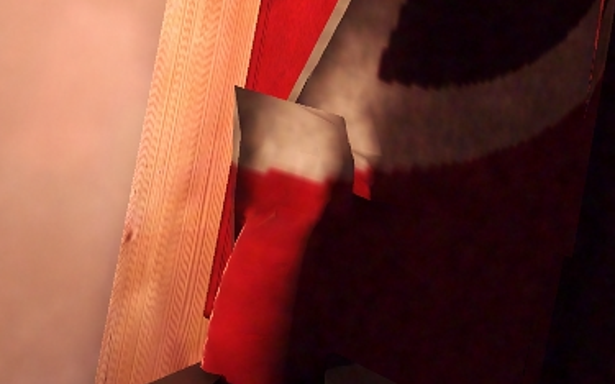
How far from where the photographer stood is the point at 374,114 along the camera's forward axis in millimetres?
103

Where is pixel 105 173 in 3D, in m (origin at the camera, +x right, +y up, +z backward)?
(-0.202, 0.019, -0.692)

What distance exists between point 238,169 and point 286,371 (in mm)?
29

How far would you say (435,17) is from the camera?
118mm

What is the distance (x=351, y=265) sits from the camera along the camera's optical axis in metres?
0.095

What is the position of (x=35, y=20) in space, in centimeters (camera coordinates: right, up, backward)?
(-25.7, 16.2, -65.8)

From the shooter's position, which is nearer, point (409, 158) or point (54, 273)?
point (409, 158)

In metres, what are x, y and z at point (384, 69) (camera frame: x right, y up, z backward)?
(0.012, 0.019, -0.109)

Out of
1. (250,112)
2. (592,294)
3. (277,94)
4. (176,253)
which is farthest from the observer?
(176,253)

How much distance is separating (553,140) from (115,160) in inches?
24.04

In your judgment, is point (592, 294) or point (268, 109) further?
point (592, 294)

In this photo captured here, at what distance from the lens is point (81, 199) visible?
0.681m

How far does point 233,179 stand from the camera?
0.092 meters

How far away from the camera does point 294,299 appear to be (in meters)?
0.078

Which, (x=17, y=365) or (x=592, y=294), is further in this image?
(x=17, y=365)

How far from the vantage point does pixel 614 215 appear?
197 millimetres

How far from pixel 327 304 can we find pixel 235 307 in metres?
0.015

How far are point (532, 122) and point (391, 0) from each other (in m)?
0.039

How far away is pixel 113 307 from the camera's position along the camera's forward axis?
0.656m

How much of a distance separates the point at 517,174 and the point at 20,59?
0.619 m

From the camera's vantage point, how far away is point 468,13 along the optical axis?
0.407 feet

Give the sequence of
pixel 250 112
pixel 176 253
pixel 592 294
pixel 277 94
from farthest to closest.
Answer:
pixel 176 253
pixel 277 94
pixel 592 294
pixel 250 112

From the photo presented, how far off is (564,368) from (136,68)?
1.931 feet
